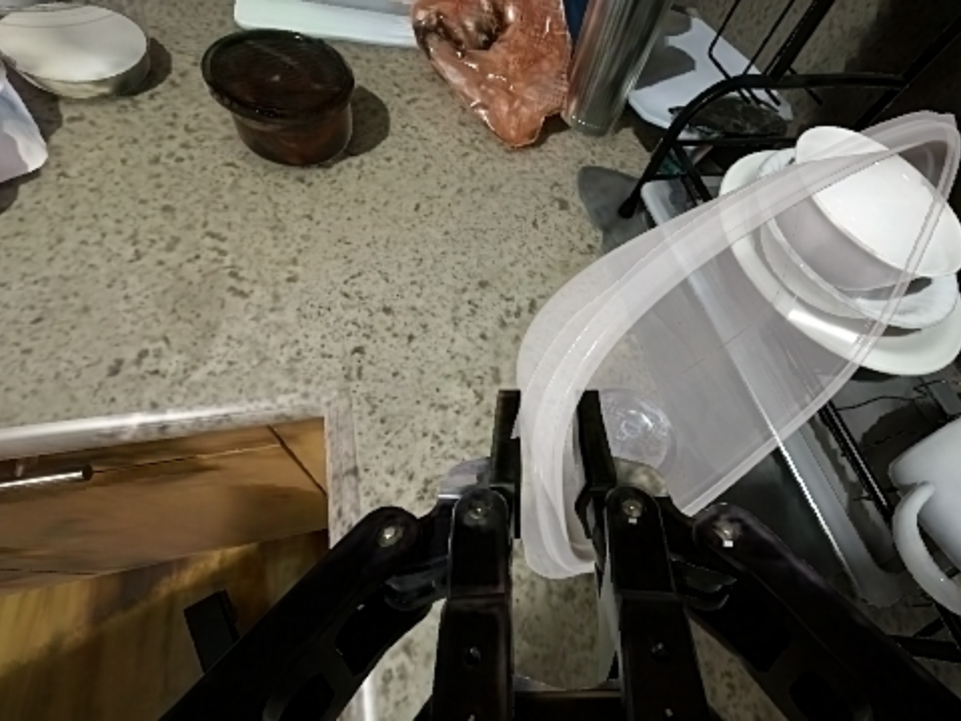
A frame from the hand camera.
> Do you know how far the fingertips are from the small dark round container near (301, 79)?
approximately 37.3 cm
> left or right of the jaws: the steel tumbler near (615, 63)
right
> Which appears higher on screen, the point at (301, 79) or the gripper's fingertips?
the point at (301, 79)
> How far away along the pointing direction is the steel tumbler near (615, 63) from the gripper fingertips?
approximately 41.0 cm
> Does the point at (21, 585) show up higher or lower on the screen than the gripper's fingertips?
lower
